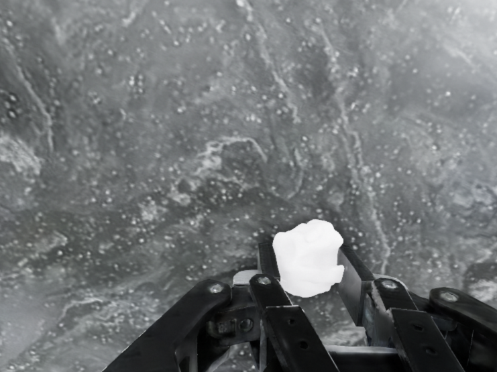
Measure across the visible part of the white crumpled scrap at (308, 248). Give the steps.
Actual span ≈ 3.3 cm
Endpoints: (303, 223), (318, 293)
Span in pixels = sqrt((318 - 303)^2 + (293 - 223)^2) = 72 px
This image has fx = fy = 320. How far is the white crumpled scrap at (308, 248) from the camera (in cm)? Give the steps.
Depth = focal length * actual span / span in pixels = 320 * 3.3 / 72 = 14.7 cm
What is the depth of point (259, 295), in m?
0.110
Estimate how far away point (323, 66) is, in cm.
13.9
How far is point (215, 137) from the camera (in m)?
0.150
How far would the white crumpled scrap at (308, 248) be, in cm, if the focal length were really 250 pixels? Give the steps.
Depth = focal length * actual span / span in pixels = 250 * 3.3 / 72 = 11.5 cm
